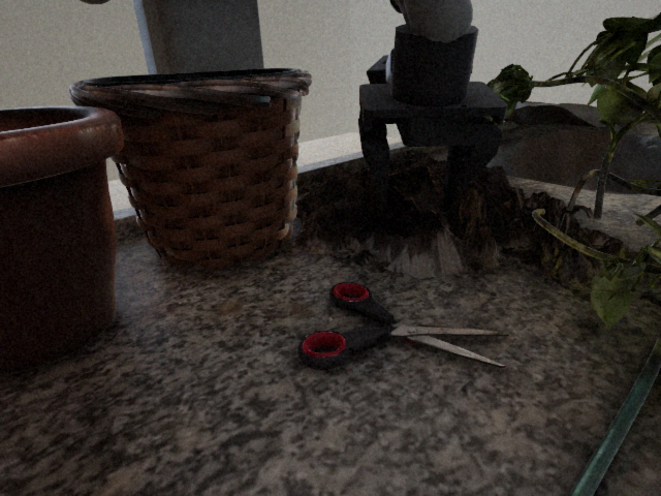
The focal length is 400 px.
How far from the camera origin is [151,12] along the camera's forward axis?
0.606 metres

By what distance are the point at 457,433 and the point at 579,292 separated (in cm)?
18.1

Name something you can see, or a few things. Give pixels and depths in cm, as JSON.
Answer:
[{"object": "green plant stake", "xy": [635, 394], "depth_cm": 21.3}, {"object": "brown wicker pot", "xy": [215, 160], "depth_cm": 31.8}, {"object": "green uprooted plant", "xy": [514, 84], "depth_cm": 39.4}, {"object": "dark brown soil clod", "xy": [426, 207], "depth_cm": 33.7}]

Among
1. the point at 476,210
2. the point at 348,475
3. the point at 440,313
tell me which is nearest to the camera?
the point at 348,475

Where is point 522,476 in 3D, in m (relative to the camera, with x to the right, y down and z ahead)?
(0.087, 0.104, 0.183)

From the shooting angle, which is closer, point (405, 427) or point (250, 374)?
point (405, 427)

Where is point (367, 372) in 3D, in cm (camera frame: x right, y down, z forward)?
(2.2, 7.6, 24.7)

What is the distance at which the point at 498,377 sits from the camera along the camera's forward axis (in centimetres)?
23.8

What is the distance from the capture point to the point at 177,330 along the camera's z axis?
0.969ft

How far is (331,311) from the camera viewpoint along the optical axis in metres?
0.308

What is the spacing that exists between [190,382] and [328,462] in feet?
0.334

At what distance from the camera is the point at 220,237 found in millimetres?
354

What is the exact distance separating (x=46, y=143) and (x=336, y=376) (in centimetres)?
20.1

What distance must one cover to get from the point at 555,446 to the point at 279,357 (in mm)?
160

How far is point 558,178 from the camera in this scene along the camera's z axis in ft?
3.132

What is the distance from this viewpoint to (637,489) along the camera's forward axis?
175 millimetres

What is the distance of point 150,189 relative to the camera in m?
0.333

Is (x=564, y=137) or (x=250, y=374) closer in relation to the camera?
(x=250, y=374)
